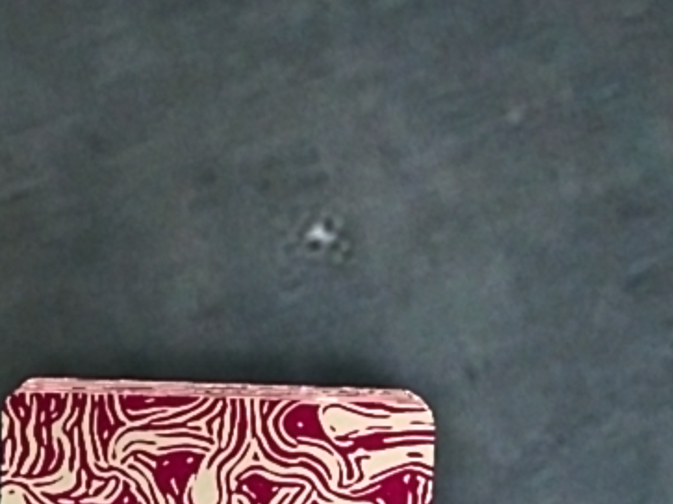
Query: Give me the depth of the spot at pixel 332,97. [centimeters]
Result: Approx. 22.7 centimeters.
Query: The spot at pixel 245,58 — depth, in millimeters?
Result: Approx. 226 millimeters.
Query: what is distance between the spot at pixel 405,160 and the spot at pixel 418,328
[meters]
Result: Approx. 0.024 meters.
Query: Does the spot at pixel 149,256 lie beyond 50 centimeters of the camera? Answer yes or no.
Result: No.
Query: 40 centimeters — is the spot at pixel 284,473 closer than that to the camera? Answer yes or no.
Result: Yes.
